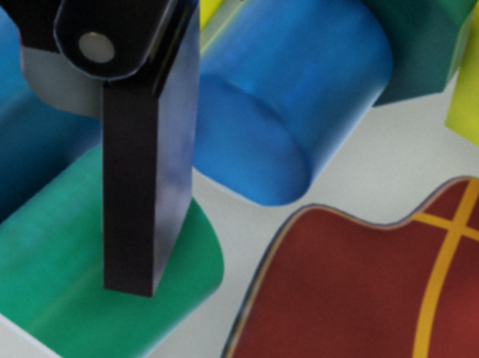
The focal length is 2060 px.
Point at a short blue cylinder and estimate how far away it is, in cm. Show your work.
Position in the image: (261, 129)
Endpoints: (212, 36), (348, 137)
Size in pixels = √((348 - 212)² + (137 - 36)²) = 169 px
True size ≈ 2.7 cm
Distance from the camera = focal length · true size / size in pixels = 2060 · 2.7 / 169 = 32.9 cm
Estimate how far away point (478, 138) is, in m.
0.356
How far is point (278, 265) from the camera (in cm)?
32.3
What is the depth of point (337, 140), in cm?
33.4
